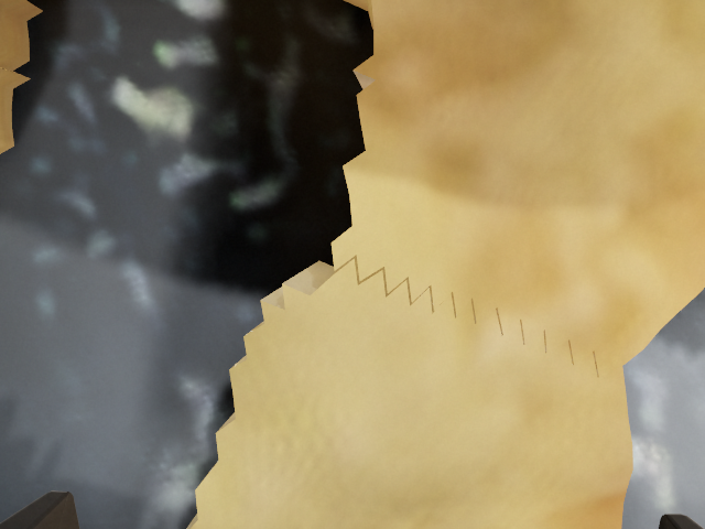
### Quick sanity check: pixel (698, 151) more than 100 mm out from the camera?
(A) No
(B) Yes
(B) Yes

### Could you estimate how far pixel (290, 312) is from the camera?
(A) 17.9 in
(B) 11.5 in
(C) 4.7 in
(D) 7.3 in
(C) 4.7 in

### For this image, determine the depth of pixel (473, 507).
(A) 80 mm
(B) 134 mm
(B) 134 mm

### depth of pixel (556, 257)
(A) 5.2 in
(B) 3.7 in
(A) 5.2 in

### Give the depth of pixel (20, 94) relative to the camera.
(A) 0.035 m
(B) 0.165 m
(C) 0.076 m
(B) 0.165 m

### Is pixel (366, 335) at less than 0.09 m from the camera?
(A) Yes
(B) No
(B) No

